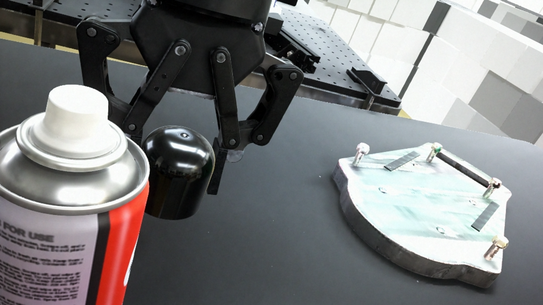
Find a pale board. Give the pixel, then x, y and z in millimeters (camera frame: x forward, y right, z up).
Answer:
[463,218], at (461, 205, -70)

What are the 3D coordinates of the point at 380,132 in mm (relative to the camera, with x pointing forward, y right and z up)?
(645, 163, 31)

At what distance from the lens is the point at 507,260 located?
0.46 m

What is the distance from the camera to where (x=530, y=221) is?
557 millimetres

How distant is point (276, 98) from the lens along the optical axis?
285 millimetres

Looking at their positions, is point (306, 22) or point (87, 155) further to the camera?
point (306, 22)

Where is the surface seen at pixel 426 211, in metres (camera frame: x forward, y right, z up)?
(0.447, 0.161, -0.061)

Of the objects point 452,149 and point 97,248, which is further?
point 452,149

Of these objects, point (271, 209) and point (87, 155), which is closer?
point (87, 155)

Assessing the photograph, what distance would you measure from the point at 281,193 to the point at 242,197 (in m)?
0.04

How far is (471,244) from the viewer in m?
0.42

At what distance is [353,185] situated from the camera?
1.452 ft

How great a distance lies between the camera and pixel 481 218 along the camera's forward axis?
471mm

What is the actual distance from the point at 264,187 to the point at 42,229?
30.5 cm

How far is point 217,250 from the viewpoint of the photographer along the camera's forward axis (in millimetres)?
331

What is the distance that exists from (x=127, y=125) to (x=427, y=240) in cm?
28.8

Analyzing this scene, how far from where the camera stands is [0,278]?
137mm
